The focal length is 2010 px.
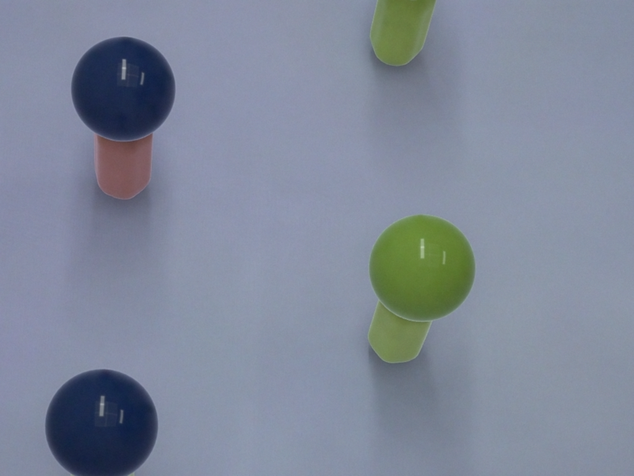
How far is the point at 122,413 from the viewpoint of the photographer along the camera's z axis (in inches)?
23.76

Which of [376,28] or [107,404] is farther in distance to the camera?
[376,28]

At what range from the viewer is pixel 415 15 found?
0.72 m

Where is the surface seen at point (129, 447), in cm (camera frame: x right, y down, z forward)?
(-5.6, 6.3, 60.5)

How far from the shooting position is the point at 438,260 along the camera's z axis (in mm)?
635

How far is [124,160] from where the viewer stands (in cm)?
69.4

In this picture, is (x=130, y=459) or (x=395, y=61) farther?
(x=395, y=61)

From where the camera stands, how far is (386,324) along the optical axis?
2.234ft

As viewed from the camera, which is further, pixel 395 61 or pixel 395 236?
pixel 395 61

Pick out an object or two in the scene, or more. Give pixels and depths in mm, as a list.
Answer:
- blue ball [119,102]: 652 mm
- green ball [403,258]: 636 mm

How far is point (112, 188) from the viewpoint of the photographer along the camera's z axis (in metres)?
0.71

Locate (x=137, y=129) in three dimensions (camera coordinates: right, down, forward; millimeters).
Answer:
(-59, -36, 660)

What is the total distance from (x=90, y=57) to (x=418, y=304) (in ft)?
0.44

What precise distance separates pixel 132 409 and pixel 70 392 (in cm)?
1.9

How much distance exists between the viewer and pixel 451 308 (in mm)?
644

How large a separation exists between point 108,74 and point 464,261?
130 millimetres

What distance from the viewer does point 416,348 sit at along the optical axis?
69.5 centimetres

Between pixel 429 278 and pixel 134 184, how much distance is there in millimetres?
131
